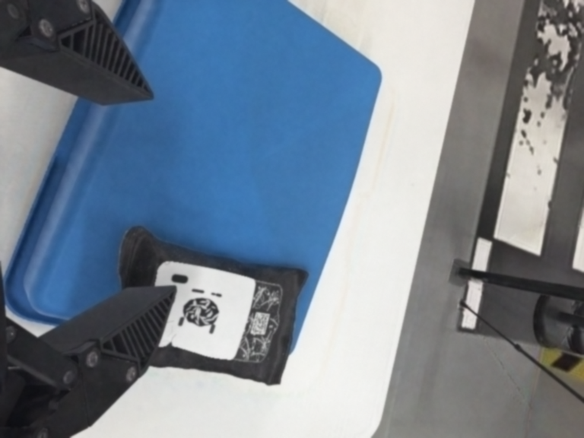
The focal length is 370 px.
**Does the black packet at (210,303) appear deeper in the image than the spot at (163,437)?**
no

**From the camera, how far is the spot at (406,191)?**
453 millimetres

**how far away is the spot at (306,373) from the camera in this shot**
396 millimetres

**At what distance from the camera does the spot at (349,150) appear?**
314 millimetres

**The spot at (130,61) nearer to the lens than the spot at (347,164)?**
yes

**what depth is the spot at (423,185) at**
466 millimetres

